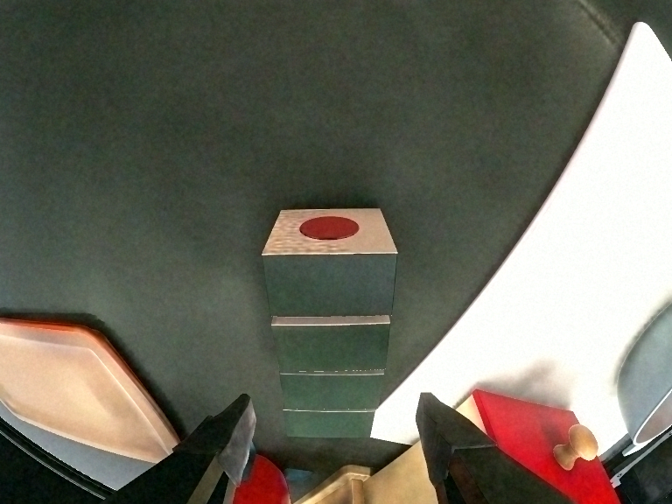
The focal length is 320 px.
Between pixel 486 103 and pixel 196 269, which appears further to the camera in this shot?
pixel 196 269

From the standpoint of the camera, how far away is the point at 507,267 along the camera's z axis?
0.405ft

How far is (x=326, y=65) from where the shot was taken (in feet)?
0.312

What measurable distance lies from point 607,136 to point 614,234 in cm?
5.0

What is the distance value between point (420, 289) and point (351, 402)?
55mm

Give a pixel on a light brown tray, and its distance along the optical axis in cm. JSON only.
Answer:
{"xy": [118, 413], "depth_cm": 17.9}

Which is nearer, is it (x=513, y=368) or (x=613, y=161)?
(x=613, y=161)

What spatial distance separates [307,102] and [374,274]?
0.061 meters

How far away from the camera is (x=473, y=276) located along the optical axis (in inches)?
5.19

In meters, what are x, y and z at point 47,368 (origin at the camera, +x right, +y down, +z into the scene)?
(-0.216, 0.087, 0.163)

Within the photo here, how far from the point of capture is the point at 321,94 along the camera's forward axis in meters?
0.100

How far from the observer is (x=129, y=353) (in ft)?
0.506

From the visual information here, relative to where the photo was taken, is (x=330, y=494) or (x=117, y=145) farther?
(x=330, y=494)

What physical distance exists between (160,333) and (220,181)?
0.090 meters

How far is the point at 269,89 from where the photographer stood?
98 mm

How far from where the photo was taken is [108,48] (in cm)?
8.6

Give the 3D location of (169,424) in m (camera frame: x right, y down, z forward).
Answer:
(-0.108, 0.112, 0.170)

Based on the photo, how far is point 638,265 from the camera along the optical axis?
12.4 cm
